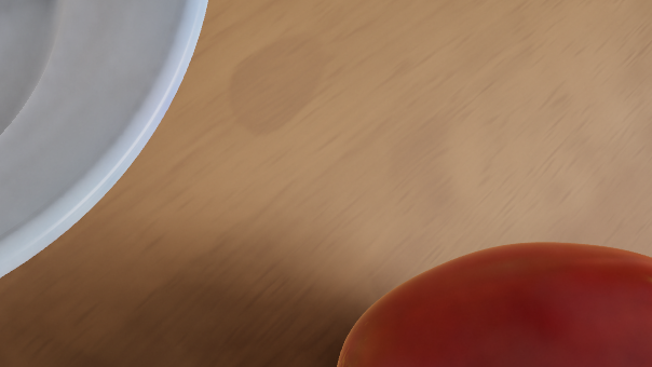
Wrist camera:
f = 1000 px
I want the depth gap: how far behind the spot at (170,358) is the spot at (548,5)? ~6.0cm.
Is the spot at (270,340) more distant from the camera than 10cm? Yes.
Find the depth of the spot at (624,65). ~24.4cm.
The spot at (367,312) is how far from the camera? ~15.3cm.
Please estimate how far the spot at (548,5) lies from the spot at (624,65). ~2.6cm.
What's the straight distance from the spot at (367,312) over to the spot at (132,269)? ~4.4cm.
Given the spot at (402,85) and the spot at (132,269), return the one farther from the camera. The spot at (402,85).
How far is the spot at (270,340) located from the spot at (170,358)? ~2.0cm.
